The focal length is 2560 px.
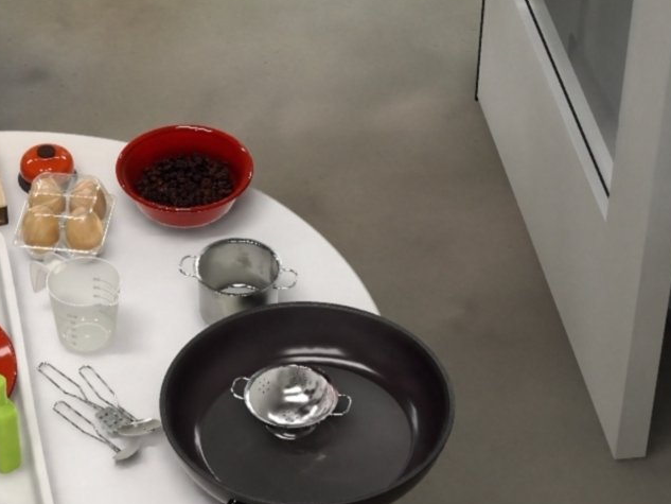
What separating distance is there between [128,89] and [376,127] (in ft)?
1.44

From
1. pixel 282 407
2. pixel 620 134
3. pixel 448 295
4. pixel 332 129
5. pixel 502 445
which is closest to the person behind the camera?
pixel 282 407

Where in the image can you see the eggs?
(58, 209)

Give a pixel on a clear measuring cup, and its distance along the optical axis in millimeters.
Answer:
[80,281], 2864 millimeters

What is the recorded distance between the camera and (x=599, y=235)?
12.177 feet

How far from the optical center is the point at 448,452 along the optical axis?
148.72 inches

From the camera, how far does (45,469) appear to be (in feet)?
8.76

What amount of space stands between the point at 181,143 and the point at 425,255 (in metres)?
1.09

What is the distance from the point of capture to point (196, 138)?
308.0 cm

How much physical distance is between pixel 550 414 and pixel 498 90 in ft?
2.15

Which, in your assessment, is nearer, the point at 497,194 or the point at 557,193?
the point at 557,193

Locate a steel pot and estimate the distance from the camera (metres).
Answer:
(250, 268), 2.923 metres

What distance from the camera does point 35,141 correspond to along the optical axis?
3139 mm

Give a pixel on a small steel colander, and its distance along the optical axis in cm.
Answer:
(298, 403), 277.7 cm

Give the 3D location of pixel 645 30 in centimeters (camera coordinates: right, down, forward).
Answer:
(40.8, -29.2, 337.9)

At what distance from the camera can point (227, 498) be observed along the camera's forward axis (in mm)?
2628

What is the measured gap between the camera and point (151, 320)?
2894mm

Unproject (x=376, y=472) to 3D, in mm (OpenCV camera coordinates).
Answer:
(44, 234, 2714)

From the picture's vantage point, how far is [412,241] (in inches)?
163.05

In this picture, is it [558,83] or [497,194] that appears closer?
[558,83]

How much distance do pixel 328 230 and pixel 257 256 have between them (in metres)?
1.25
